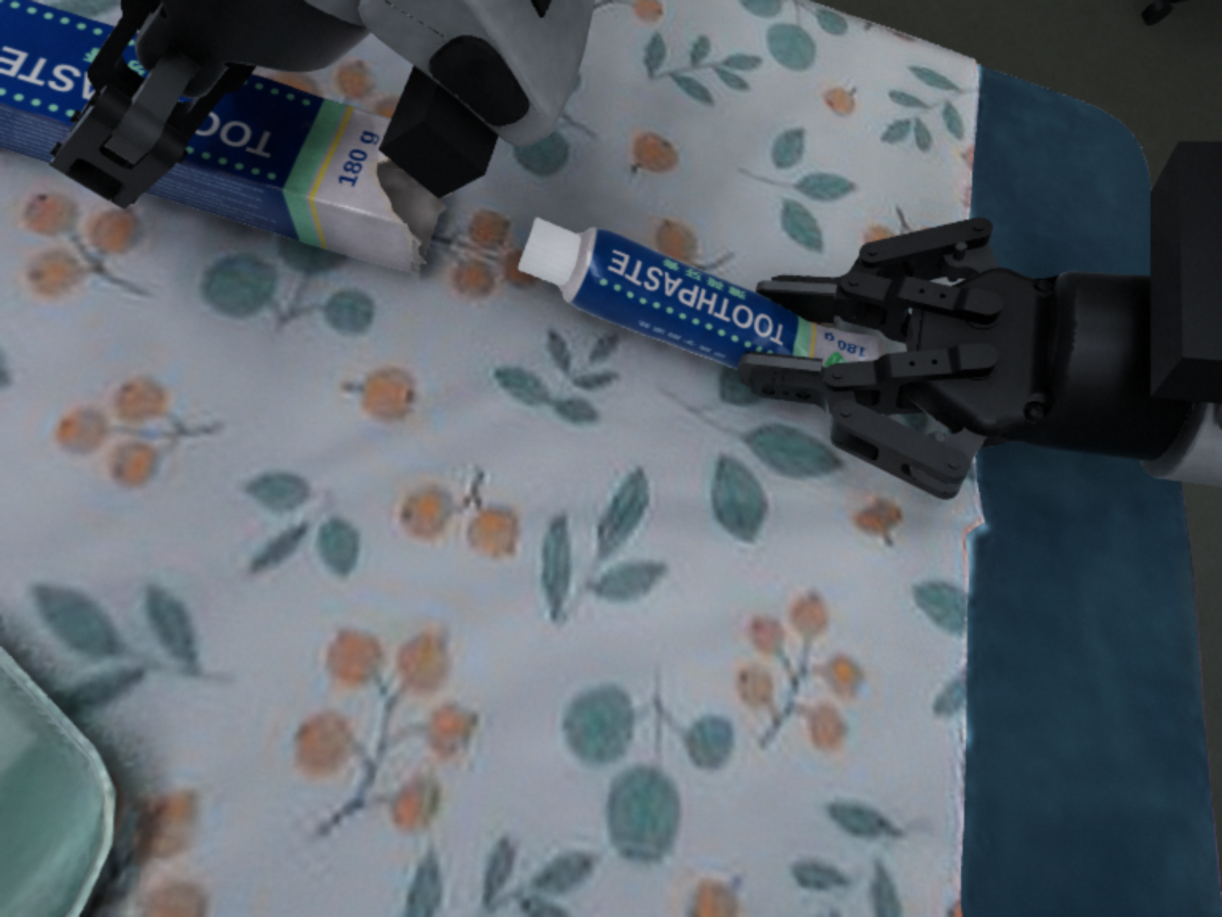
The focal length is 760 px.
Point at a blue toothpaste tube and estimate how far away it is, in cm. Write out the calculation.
Position in the image: (648, 288)
Opposite edges: (705, 358), (735, 283)
Apparent size = sqrt((735 - 705)^2 + (358 - 283)^2) = 81 px
True size: about 3.7 cm
Distance = focal length * true size / apparent size = 760 * 3.7 / 81 = 34.7 cm
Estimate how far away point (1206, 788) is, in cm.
36.3
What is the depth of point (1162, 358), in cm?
25.2
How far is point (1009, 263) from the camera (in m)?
0.442
